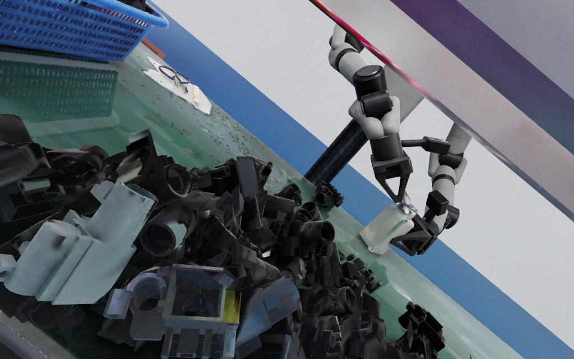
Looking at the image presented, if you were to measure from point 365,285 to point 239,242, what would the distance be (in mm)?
279

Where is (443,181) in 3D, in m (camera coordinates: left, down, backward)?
(-0.475, 0.006, -0.891)

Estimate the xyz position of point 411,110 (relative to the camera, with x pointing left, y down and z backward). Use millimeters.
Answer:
(-413, -229, -971)

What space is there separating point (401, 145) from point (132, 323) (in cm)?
53.3

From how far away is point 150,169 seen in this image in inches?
8.16

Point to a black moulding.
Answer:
[303, 237]

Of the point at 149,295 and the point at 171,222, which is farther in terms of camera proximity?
the point at 171,222

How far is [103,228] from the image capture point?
0.170 m

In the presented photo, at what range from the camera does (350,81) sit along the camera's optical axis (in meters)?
0.662

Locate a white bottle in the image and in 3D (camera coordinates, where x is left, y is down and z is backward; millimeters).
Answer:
(379, 226), at (-202, 103, -643)

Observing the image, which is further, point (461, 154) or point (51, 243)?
point (461, 154)

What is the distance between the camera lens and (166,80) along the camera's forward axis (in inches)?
25.35

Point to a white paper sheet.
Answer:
(206, 103)

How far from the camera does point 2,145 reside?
0.162 meters

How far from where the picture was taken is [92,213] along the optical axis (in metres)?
0.217

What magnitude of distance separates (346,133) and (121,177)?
103.7 centimetres

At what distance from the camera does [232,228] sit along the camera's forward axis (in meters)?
0.239

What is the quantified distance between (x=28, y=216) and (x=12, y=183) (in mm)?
45

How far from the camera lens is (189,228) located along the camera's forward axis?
8.54 inches

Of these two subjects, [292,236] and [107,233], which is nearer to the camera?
[107,233]

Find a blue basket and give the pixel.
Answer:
[72,42]
